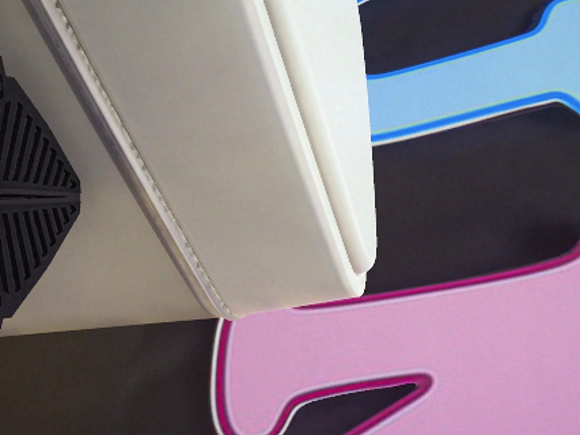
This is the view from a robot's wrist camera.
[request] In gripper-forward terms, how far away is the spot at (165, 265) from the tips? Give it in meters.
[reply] 0.028 m.
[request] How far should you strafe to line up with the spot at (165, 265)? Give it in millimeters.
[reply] Right 29 mm.
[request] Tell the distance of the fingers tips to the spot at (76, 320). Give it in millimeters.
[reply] 65 mm.
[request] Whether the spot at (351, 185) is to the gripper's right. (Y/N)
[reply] Y.
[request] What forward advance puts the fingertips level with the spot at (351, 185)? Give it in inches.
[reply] 1.3 in.
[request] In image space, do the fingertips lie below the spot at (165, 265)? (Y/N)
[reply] N.
